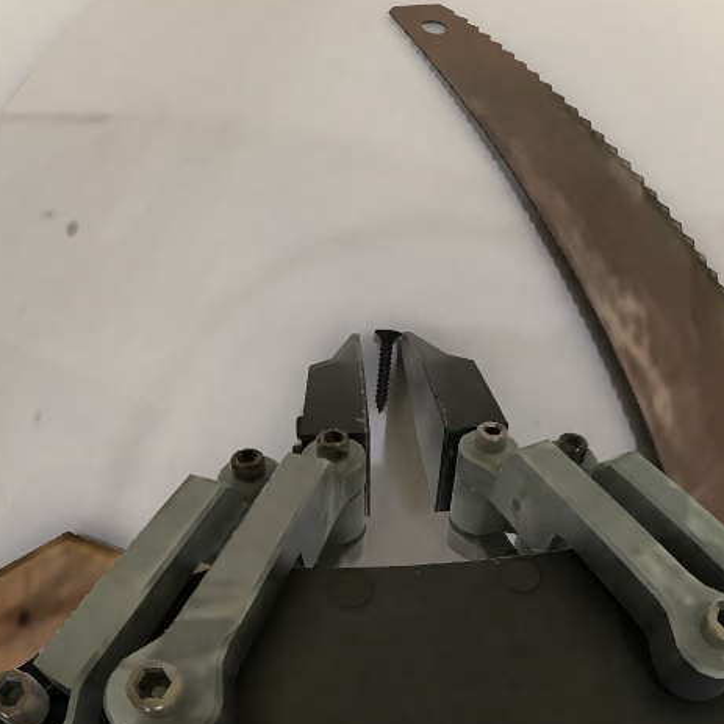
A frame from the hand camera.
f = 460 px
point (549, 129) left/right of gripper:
right
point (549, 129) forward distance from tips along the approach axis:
5cm
